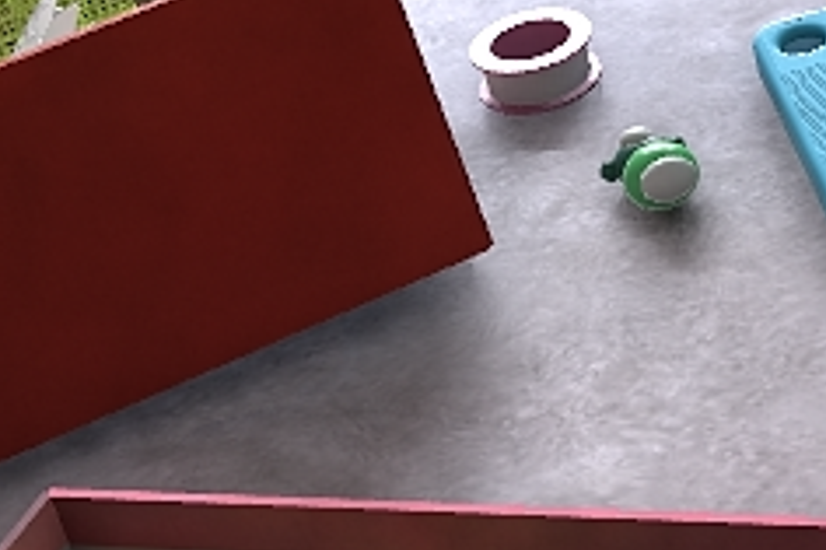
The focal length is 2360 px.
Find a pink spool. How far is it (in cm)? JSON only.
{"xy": [544, 43], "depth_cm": 81.5}
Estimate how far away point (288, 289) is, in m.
0.671
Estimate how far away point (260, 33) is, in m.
0.639
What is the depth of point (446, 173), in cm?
67.6
